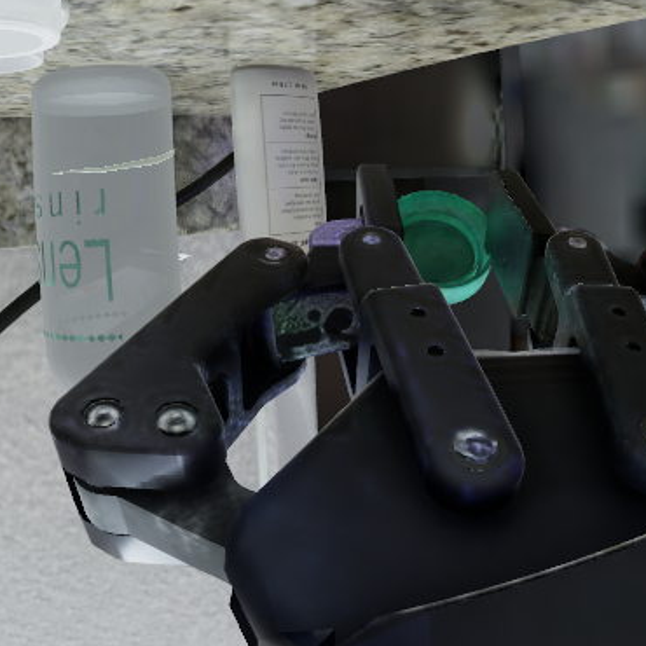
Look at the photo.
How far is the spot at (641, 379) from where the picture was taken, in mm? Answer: I'd say 85 mm.
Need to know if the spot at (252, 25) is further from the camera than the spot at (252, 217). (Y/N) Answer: N
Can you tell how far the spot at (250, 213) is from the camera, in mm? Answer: I'd say 253 mm.
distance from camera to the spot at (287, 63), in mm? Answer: Close to 248 mm.
